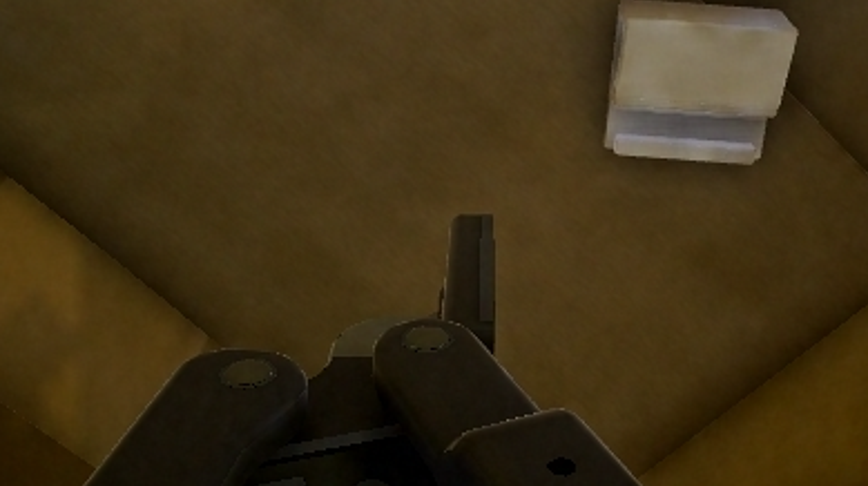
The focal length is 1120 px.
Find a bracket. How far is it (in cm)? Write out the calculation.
Pixel: (715, 85)
Opposite edges: (611, 75), (782, 88)
Size in pixels = sqrt((782 - 611)^2 + (88 - 75)^2) = 171 px
Physical size ≈ 4.4 cm
Distance from the camera = focal length * physical size / size in pixels = 1120 * 4.4 / 171 = 28.8 cm
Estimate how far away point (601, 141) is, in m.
0.309
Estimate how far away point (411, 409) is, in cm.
11.0
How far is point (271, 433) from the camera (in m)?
0.108
